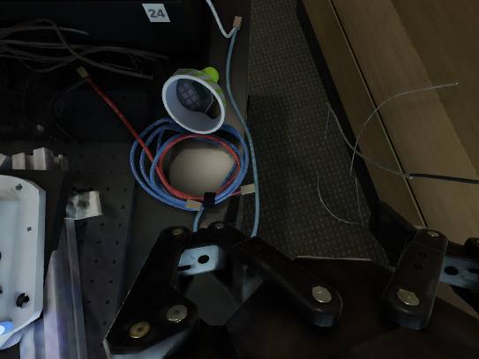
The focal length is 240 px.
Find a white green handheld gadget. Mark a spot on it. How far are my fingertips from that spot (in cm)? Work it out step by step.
Where the fingertips would meet: at (302, 203), depth: about 17.1 cm
White green handheld gadget: at (179, 95), depth: about 35.1 cm
Ahead = object depth - fingertip depth = 35.1 - 17.1 = 18.0 cm
Right of the fingertips: about -14.5 cm
Down from the fingertips: about -14.5 cm
Distance = sqrt(ahead^2 + right^2 + down^2) = sqrt(18.0^2 + (-14.5)^2 + (-14.5)^2) = 27.3 cm
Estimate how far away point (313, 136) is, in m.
1.171
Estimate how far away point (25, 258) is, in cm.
27.1
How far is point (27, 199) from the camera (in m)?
0.287
